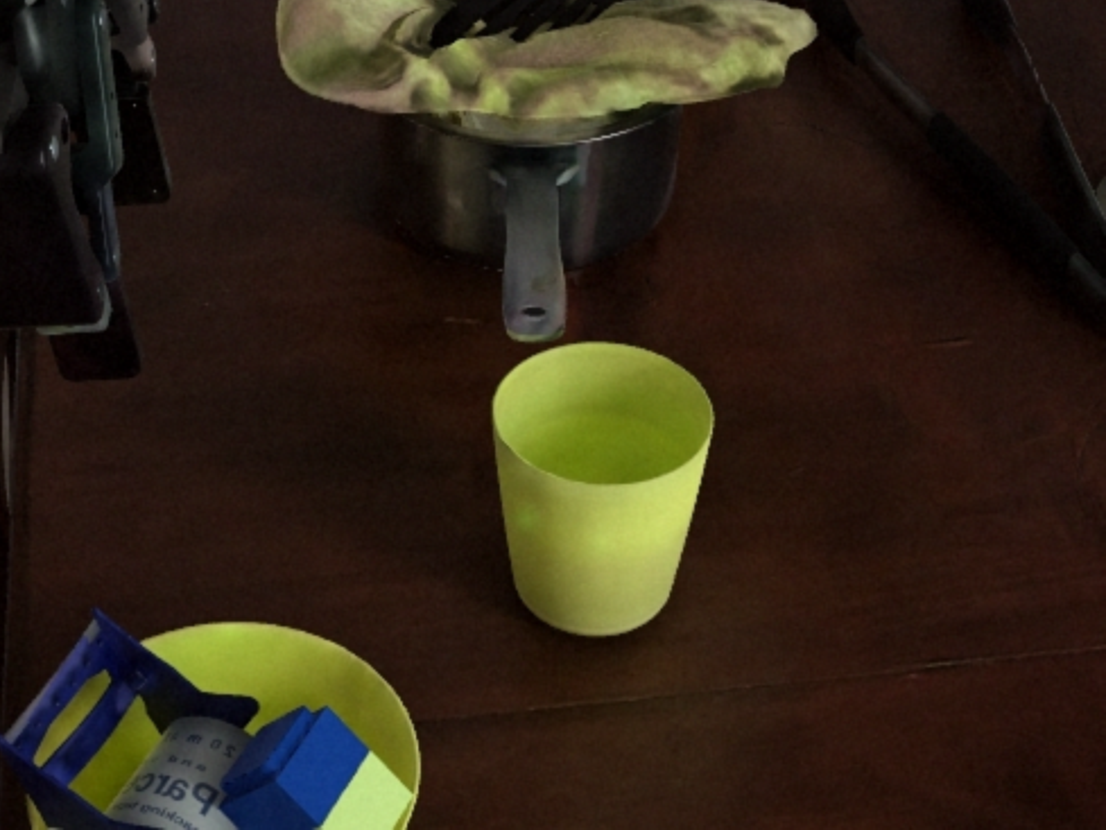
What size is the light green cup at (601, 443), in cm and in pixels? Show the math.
Actual size ~ 10.4 cm
Opposite edges: (601, 341), (601, 634)
Size in the image = 634 - 341 = 293 px
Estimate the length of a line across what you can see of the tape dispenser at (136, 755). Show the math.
Actual size ~ 6.3 cm
Opposite edges: (34, 696), (218, 802)
Size in the image = sqrt((218 - 34)**2 + (802 - 696)**2) = 212 px
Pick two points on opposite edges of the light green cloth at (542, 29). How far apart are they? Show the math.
Actual size ~ 22.6 cm
Opposite edges: (278, 39), (811, 19)
Size in the image = sqrt((811 - 278)**2 + (39 - 19)**2) = 533 px
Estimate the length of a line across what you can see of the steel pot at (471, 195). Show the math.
Actual size ~ 11.6 cm
Opposite edges: (405, 229), (662, 219)
Size in the image = sqrt((662 - 405)**2 + (229 - 219)**2) = 257 px
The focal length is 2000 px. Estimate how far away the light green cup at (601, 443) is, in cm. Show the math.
Depth = focal length * actual size / size in the image = 2000 * 10.4 / 293 = 71.0 cm
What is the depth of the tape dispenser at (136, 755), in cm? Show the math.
Depth = focal length * actual size / size in the image = 2000 * 6.3 / 212 = 59.4 cm
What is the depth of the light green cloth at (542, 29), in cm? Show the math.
Depth = focal length * actual size / size in the image = 2000 * 22.6 / 533 = 84.8 cm
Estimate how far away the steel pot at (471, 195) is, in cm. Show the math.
Depth = focal length * actual size / size in the image = 2000 * 11.6 / 257 = 90.3 cm
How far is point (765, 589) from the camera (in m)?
0.730
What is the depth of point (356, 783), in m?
0.587
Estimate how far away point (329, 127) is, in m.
0.985
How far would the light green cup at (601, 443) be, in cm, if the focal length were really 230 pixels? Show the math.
Depth = focal length * actual size / size in the image = 230 * 10.4 / 293 = 8.2 cm
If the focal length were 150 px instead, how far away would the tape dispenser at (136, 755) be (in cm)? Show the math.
Depth = focal length * actual size / size in the image = 150 * 6.3 / 212 = 4.5 cm
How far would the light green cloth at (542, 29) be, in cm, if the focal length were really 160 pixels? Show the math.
Depth = focal length * actual size / size in the image = 160 * 22.6 / 533 = 6.8 cm
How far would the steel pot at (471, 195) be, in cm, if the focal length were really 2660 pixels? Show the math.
Depth = focal length * actual size / size in the image = 2660 * 11.6 / 257 = 120.1 cm
